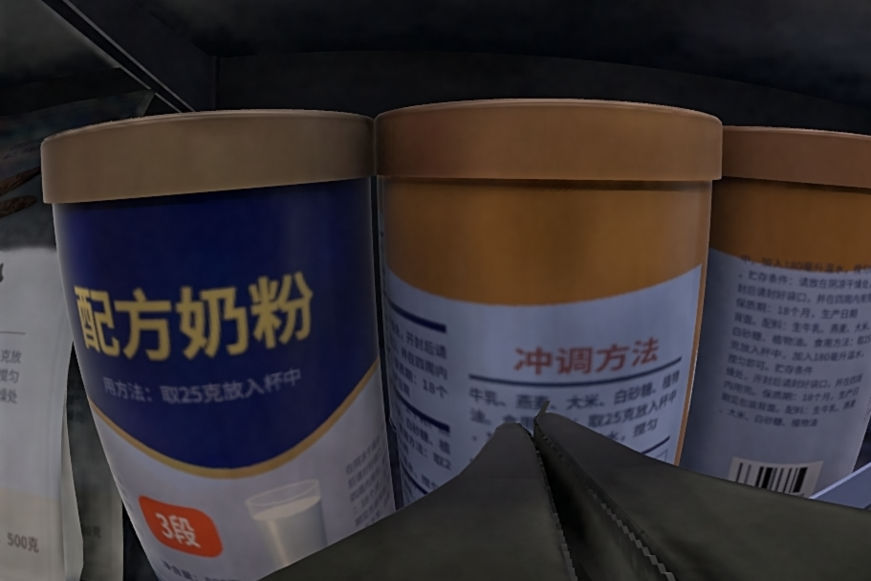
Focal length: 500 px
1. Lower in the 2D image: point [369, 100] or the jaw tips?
In the 2D image, the jaw tips appear lower than point [369, 100].
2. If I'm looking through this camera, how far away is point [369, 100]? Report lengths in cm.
42.3 cm or so.
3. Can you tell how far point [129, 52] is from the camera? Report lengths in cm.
Depth: 21.1 cm.
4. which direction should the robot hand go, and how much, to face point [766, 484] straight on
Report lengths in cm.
That's 12.4 cm to the right and 9.7 cm down.
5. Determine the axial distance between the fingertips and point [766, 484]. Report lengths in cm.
9.9 cm or so.
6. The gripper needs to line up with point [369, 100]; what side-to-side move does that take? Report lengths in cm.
My estimate is 11.3 cm to the left.
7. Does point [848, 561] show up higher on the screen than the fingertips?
No.
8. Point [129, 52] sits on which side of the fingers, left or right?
I'm going with left.
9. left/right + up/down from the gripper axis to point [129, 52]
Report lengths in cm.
The sideways and vertical offset from the gripper's axis to point [129, 52] is 20.3 cm to the left and 11.4 cm up.
